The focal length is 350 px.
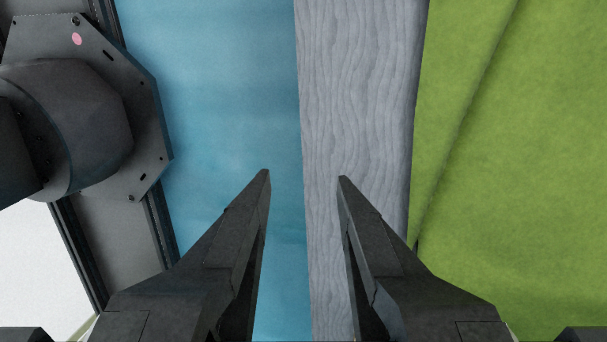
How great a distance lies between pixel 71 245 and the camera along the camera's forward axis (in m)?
0.50

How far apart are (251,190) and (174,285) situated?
0.178ft

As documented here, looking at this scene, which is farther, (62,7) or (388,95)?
(62,7)

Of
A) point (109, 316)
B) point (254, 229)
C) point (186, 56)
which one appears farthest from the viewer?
point (186, 56)

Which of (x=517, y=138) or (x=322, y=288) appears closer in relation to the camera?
(x=517, y=138)

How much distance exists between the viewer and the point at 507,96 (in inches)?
6.59

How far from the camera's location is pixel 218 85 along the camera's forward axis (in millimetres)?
335

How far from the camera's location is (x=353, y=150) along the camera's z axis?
20.8 cm

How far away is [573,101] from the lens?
0.16m

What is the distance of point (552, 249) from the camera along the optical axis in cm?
19.5

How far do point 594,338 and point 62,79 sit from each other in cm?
38.4

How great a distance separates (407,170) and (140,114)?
0.27 metres

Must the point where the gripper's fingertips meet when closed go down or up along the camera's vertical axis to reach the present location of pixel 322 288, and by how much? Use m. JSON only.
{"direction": "down", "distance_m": 0.082}

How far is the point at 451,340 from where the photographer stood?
77 millimetres

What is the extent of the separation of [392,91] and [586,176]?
105 mm

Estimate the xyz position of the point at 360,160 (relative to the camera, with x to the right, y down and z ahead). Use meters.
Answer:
(0.034, -0.006, 0.210)

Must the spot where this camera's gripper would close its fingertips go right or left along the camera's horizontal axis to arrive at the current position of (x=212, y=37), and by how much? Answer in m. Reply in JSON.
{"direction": "left", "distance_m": 0.083}

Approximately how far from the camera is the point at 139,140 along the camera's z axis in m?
0.36

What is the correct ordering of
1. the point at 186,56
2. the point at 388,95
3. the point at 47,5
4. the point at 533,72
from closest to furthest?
the point at 533,72 < the point at 388,95 < the point at 186,56 < the point at 47,5

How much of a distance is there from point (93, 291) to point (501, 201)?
0.58 meters

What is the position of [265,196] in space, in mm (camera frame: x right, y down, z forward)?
(-16, 11, 145)

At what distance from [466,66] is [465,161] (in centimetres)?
5.1

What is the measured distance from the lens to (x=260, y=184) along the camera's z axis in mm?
142

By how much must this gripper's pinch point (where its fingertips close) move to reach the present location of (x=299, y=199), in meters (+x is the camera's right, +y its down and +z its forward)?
(-0.005, 0.021, 0.213)

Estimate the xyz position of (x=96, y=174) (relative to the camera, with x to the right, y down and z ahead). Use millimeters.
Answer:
(-206, 4, 343)

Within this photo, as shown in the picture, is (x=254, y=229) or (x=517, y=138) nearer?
(x=254, y=229)

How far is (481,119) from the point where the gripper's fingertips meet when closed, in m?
0.10
